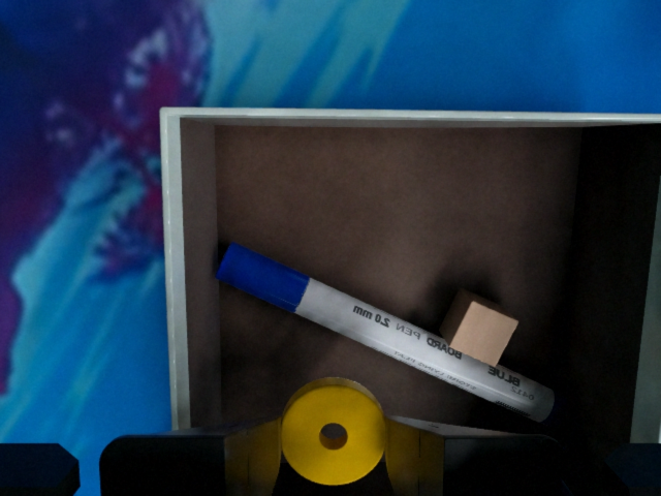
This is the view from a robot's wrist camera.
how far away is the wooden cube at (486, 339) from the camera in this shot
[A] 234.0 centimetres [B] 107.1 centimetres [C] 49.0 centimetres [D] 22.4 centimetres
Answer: D
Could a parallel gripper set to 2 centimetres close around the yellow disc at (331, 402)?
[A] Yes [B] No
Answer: B
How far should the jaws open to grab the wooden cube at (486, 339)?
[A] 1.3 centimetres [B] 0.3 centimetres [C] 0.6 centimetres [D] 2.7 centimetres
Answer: D
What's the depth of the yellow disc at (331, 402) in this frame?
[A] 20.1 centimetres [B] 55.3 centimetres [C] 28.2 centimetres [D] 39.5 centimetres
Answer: A
